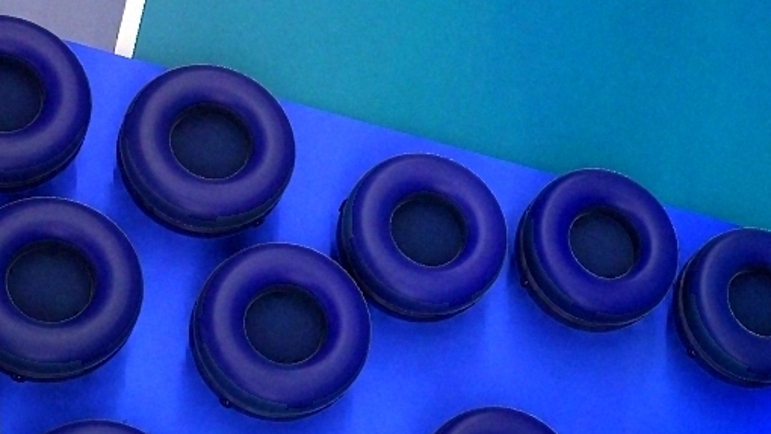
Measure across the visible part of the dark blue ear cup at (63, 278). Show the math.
Real span ≈ 8.1 cm
Opposite edges: (63, 198), (63, 382)
Span in the image = 382 - 198 = 184 px
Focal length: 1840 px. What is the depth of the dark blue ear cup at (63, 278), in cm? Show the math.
Depth = focal length · real span / span in the image = 1840 · 8.1 / 184 = 81.0 cm
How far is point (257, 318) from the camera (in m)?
0.837
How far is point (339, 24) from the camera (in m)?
0.949
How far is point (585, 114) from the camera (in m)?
0.983
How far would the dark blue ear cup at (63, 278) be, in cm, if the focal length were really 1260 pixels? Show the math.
Depth = focal length · real span / span in the image = 1260 · 8.1 / 184 = 55.5 cm
